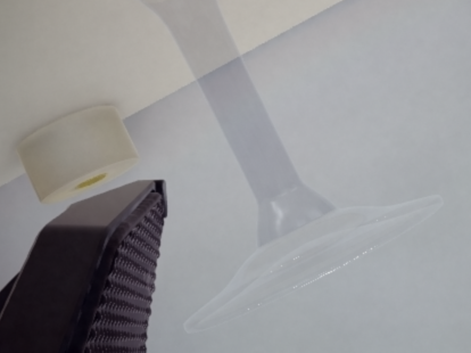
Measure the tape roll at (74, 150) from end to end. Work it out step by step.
True span ≈ 9.3 cm
Edges: (28, 176), (126, 129)
Apparent span = √((126 − 28)² + (176 − 129)²) = 109 px
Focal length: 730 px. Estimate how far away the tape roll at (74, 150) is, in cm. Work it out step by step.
Depth = focal length × true span / apparent span = 730 × 9.3 / 109 = 62.3 cm
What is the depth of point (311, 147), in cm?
73.0
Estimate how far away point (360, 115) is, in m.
0.721
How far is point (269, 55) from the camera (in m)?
0.736
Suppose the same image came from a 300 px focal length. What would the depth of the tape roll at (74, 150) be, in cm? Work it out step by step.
Depth = focal length × true span / apparent span = 300 × 9.3 / 109 = 25.6 cm
